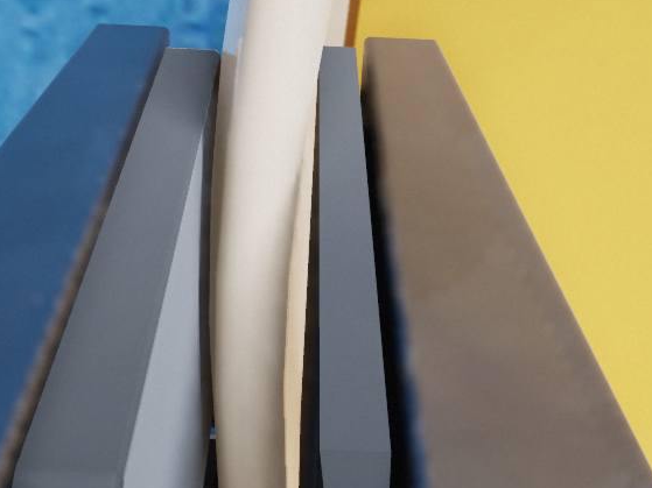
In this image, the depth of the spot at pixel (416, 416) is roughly 37 millimeters.
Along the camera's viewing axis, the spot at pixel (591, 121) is 105 millimeters out.
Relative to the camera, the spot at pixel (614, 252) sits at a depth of 113 millimeters.
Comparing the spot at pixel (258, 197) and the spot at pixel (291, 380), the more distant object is the spot at pixel (291, 380).
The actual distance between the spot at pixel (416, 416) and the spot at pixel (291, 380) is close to 50 millimeters.
